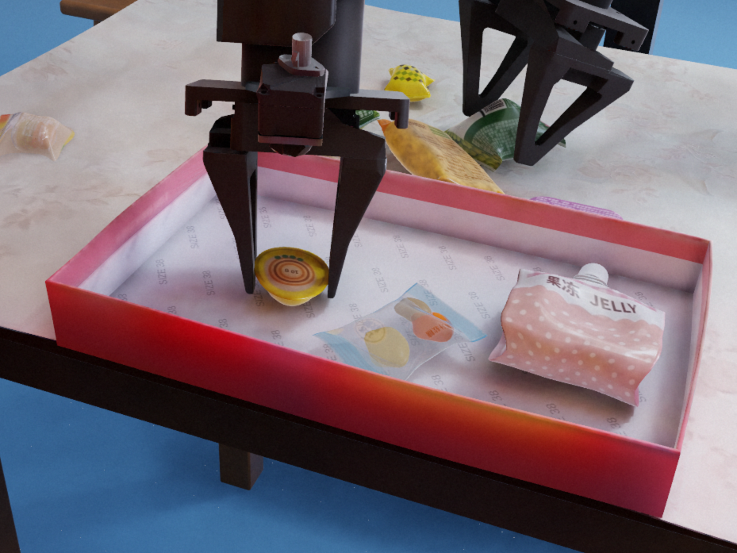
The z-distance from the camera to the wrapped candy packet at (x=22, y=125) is 0.619 m.
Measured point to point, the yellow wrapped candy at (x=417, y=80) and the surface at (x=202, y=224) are 0.227 m apart.
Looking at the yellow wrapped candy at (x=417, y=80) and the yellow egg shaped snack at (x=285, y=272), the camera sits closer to the yellow egg shaped snack.
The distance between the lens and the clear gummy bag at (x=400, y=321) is 0.468 m.
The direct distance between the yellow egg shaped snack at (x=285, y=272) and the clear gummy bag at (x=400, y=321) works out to 0.070 m.
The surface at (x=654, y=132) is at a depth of 0.709 m.
